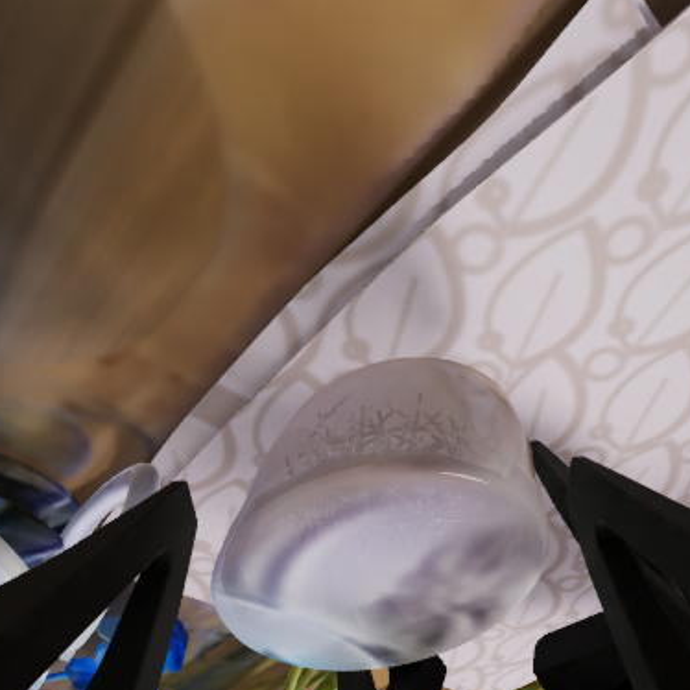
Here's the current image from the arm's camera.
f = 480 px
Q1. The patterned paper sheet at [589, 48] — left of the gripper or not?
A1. No.

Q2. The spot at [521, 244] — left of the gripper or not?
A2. No.

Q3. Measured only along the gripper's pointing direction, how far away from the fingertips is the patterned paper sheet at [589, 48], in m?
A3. Around 0.032 meters.

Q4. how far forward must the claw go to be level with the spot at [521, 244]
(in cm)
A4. Around 3.6 centimeters.

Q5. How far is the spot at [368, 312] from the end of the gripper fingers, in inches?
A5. Around 1.9 inches.

